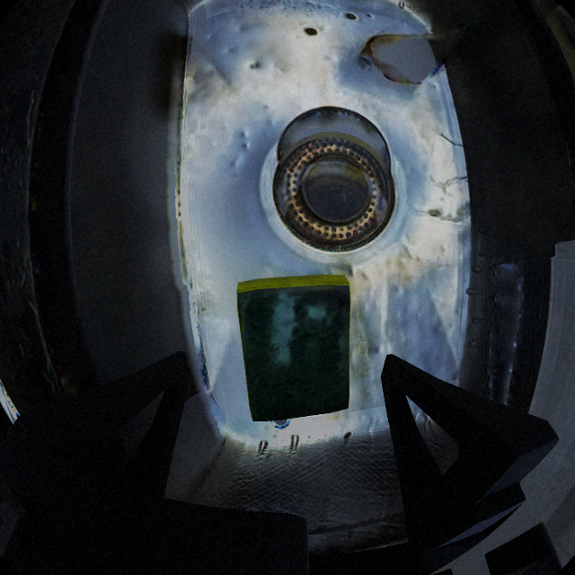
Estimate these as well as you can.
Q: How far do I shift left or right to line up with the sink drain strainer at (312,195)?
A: Right: 18 millimeters
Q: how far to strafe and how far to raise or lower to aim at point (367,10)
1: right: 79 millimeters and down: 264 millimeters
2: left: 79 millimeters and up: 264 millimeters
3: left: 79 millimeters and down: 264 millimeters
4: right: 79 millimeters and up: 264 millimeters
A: 4
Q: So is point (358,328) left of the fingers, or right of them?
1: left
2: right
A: 2
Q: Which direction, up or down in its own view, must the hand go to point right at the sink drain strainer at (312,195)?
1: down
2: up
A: 2
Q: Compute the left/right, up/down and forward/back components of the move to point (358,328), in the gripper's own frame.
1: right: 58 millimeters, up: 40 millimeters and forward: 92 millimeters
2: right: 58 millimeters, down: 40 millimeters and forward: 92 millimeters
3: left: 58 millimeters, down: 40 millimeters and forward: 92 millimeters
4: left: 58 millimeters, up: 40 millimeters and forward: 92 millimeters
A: 2
